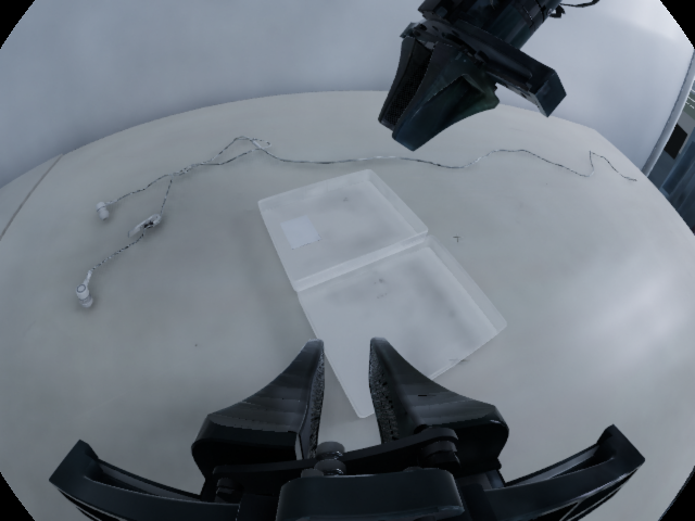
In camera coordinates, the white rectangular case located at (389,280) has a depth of 19.0 centimeters.
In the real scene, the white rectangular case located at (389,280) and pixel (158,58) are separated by 52.3 centimeters, point to point.
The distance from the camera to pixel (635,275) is 20.1 centimeters.
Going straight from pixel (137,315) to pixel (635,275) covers 49.2 centimeters.
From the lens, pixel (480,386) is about 14.5 centimeters away.
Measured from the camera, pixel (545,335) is 16.4 centimeters away.
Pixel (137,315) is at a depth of 16.5 centimeters.
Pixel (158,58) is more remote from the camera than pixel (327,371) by 16.3 centimeters.
